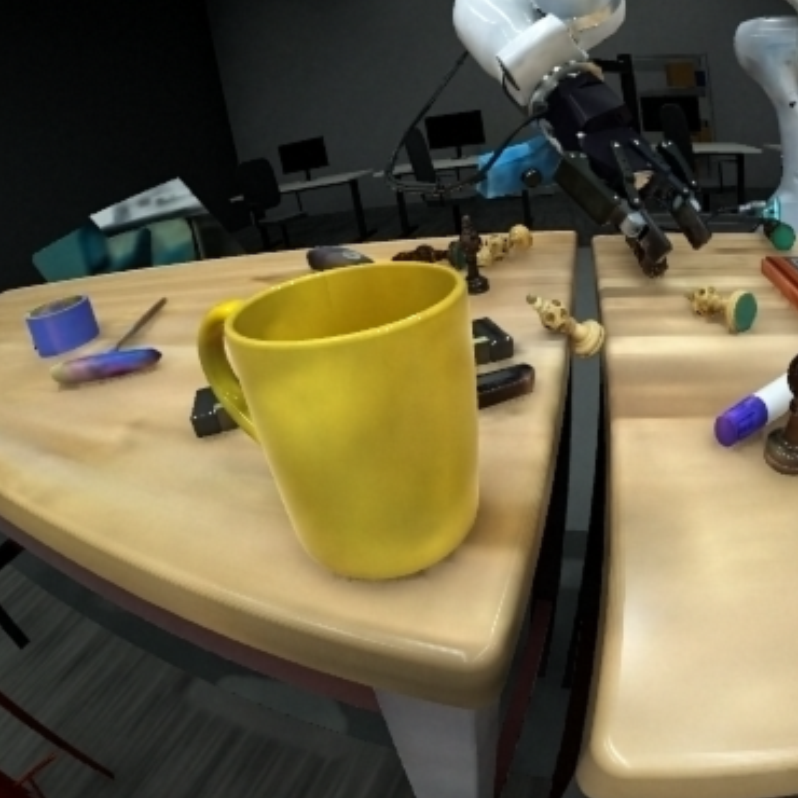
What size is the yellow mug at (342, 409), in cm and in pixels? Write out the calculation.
Actual size ≈ 12.5 cm
Edges: (327, 270), (361, 577)
Size in pixels = √((361 − 327)² + (577 − 270)²) = 309 px
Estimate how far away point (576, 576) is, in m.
1.184
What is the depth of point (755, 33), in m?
0.517
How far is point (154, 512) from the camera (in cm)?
24.2
